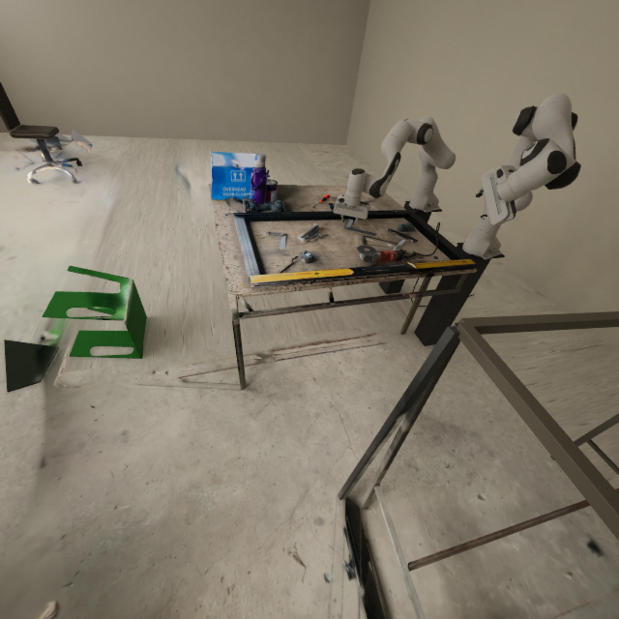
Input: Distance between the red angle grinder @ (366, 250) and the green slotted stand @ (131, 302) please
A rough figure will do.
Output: 5 feet
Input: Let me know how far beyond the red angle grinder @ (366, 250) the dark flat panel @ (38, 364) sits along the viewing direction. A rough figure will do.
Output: 1 foot
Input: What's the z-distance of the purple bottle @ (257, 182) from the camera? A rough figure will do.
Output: 6 feet
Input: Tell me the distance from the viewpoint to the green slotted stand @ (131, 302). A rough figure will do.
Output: 6 feet
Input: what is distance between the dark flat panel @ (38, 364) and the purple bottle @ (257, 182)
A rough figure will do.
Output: 5 feet
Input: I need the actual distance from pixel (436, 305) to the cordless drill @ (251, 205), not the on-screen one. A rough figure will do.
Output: 4 feet
